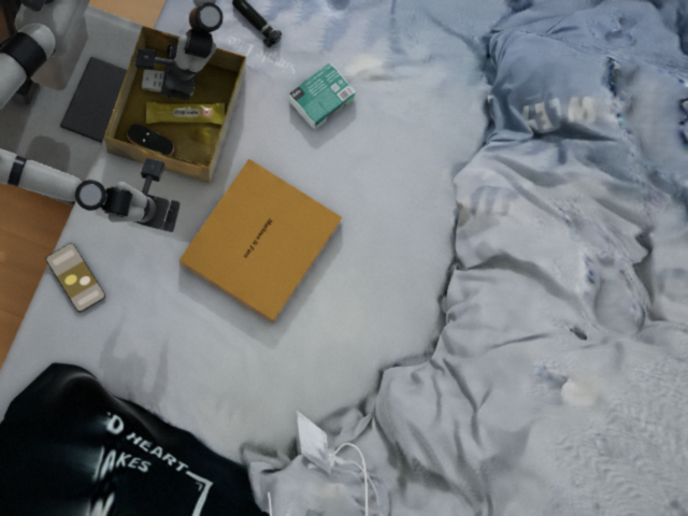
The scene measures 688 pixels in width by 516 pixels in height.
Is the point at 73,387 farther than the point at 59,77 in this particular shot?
No

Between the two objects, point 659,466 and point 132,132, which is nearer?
point 659,466

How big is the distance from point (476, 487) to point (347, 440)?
355 mm

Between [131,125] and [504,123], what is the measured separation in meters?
0.86

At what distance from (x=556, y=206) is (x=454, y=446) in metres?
0.60

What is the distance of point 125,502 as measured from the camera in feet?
13.92

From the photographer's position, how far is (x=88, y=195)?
4.14 metres

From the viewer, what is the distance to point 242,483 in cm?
436.8

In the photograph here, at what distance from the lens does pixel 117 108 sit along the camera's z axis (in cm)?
450.5

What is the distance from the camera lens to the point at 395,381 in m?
4.39

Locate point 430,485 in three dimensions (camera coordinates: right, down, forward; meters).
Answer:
(0.186, 0.489, 4.279)

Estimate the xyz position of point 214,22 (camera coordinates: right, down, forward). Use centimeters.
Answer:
(-28.5, -51.8, 437.2)

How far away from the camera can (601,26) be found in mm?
4584

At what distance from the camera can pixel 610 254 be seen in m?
4.43

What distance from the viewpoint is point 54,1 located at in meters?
4.34

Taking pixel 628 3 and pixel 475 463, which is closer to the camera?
pixel 475 463

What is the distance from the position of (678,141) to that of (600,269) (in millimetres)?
348

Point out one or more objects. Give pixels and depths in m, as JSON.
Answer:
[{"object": "white corded square", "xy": [315, 442], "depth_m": 4.386}, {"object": "smartphone", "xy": [74, 269], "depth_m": 4.485}, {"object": "green white package", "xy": [328, 89], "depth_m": 4.592}, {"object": "brown box lid", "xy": [256, 239], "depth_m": 4.493}, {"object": "yellow snack packet", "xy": [218, 116], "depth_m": 4.595}, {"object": "black cylinder", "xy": [270, 36], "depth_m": 4.621}]
